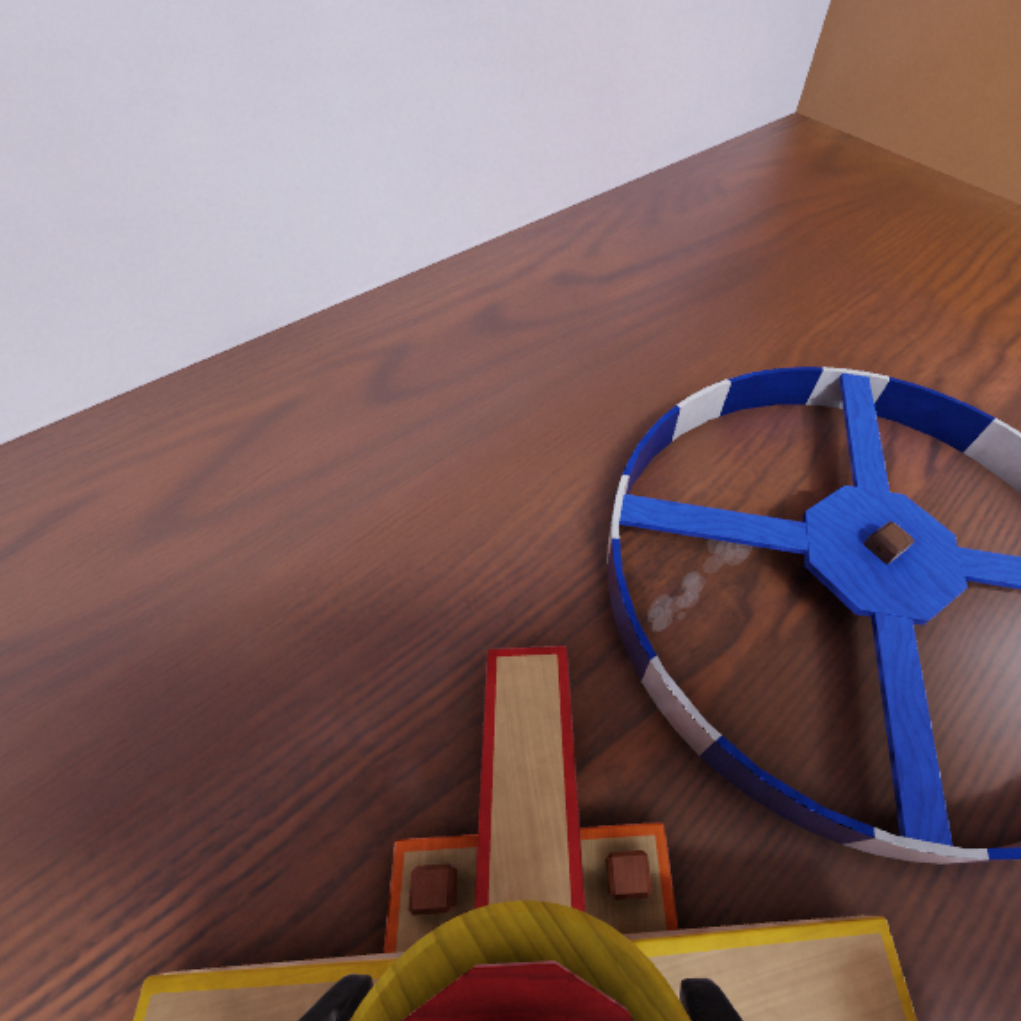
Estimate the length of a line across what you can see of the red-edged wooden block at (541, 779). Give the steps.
Actual size ≈ 3.1 cm
Edge pixels: (480, 779), (575, 779)
Apparent size = 575 − 480 = 95 px
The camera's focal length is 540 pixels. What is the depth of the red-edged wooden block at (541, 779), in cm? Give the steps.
Depth = focal length × actual size ÷ apparent size = 540 × 3.1 ÷ 95 = 17.6 cm
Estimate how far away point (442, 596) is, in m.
0.26
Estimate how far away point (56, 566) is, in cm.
25.9
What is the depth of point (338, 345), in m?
0.35
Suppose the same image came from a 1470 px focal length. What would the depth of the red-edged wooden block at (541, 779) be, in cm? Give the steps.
Depth = focal length × actual size ÷ apparent size = 1470 × 3.1 ÷ 95 = 48.0 cm
